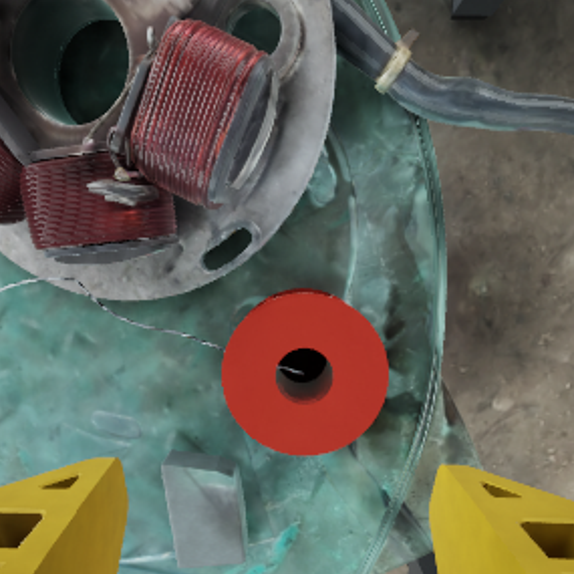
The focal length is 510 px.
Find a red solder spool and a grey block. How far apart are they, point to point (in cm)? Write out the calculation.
Red solder spool: at (272, 413), depth: about 14.2 cm
Grey block: at (202, 500), depth: about 16.0 cm
Gap in the image plane: about 3.7 cm
Depth gap = 16.0 - 14.2 = 1.8 cm
Distance = sqrt(gap in the image plane^2 + depth gap^2) = sqrt(3.7^2 + 1.8^2) = 4.1 cm
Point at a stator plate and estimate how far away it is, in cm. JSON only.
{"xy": [19, 172], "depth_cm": 12.5}
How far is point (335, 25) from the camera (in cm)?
13.5
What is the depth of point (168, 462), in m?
0.161
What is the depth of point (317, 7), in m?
0.132
